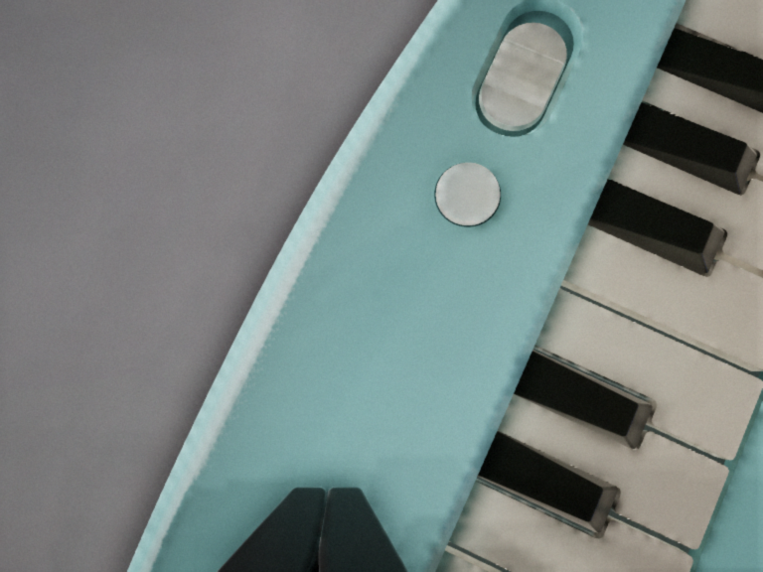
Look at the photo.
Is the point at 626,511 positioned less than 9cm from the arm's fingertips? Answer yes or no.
yes
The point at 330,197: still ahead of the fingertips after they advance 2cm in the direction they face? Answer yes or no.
yes
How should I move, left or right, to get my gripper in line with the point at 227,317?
left
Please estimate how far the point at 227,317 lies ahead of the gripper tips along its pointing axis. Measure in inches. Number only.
2.0
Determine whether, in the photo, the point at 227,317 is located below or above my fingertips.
above
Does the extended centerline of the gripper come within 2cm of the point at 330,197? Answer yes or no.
no
